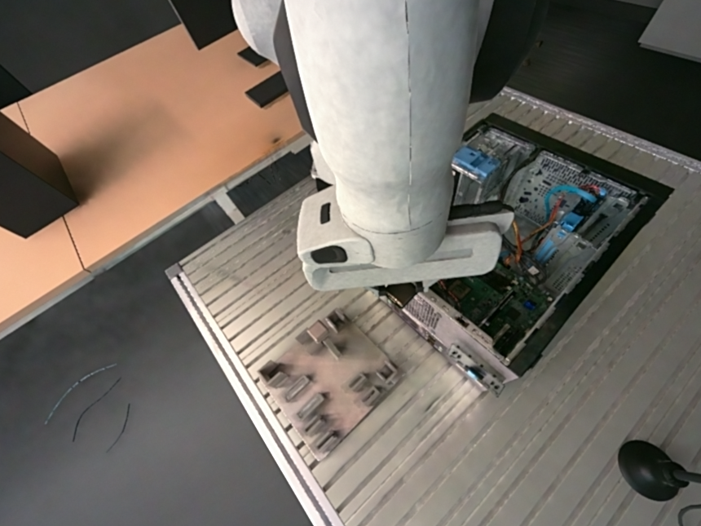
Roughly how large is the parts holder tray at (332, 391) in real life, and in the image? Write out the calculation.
Actual size ≈ 22.2 cm
Opposite edges: (286, 418), (368, 336)
Size in the image = √((368 − 286)² + (418 − 336)²) = 116 px
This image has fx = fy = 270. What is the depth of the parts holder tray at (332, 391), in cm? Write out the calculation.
Depth = focal length × actual size / size in the image = 270 × 22.2 / 116 = 51.7 cm
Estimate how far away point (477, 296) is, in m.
0.56
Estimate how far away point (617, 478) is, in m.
0.42
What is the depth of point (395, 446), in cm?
47.4
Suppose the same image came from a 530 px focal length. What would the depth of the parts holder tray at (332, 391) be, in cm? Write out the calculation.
Depth = focal length × actual size / size in the image = 530 × 22.2 / 116 = 101.4 cm
